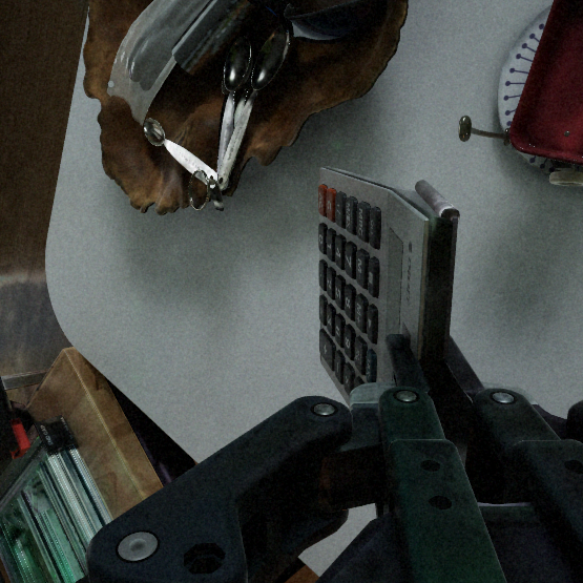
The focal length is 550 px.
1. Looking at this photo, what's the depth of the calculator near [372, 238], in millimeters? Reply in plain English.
About 194 mm from the camera.
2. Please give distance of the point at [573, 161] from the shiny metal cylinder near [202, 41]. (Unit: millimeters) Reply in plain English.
I get 288 mm.
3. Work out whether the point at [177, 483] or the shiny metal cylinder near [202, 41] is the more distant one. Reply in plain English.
The farther one is the shiny metal cylinder near [202, 41].
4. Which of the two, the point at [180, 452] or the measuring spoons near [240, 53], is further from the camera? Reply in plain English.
Looks like the point at [180, 452].
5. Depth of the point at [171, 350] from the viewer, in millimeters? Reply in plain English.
It's 545 mm away.
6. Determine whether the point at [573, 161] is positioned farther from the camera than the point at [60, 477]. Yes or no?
no
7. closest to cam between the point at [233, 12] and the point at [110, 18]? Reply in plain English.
It looks like the point at [233, 12] is nearer.
